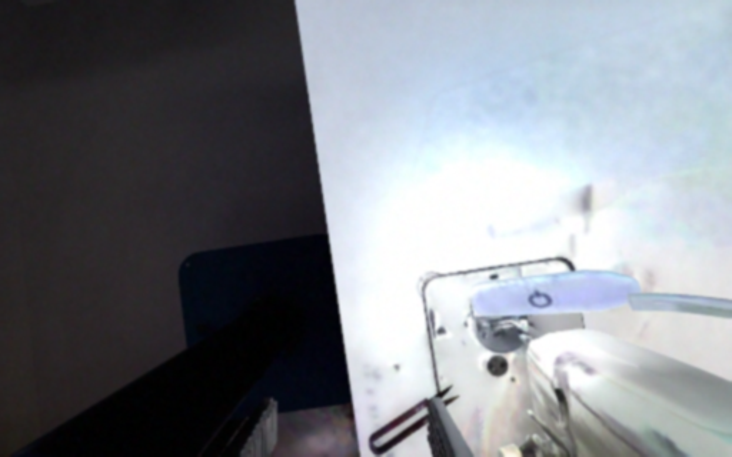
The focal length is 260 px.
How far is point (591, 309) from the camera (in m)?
0.140
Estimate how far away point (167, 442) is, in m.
0.318
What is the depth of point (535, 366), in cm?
20.6
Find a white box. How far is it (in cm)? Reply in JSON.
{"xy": [578, 299], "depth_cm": 14.1}
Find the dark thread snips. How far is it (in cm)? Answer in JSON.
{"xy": [388, 446], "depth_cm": 29.6}
